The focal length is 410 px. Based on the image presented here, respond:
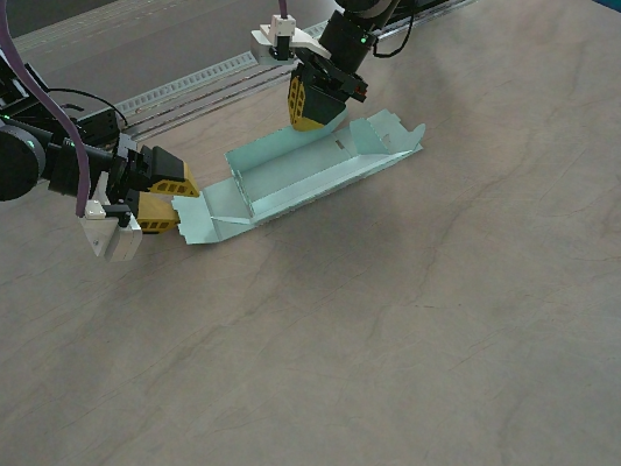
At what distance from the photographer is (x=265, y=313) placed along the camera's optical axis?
417 millimetres

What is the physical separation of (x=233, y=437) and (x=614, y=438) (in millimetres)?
299

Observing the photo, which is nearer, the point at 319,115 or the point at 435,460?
the point at 435,460

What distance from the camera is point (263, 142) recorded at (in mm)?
529

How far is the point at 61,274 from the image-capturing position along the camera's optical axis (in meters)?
0.506

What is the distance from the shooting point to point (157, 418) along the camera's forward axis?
375mm

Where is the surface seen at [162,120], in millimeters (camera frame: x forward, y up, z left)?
(665, 182, 238)

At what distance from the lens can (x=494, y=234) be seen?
41.7 centimetres

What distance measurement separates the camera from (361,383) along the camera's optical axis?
0.356 m

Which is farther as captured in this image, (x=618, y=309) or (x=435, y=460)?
(x=618, y=309)

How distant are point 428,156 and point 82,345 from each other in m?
0.448

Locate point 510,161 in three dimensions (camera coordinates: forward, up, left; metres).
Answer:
(0.471, 0.085, -0.237)

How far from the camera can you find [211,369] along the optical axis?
393 millimetres

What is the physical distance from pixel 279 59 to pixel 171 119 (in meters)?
0.299

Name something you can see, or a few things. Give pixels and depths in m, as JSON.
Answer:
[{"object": "unfolded light blue box", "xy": [284, 157], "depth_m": 0.550}]

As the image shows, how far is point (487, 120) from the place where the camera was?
1.702 feet

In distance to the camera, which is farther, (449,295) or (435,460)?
(449,295)

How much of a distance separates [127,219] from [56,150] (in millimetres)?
109
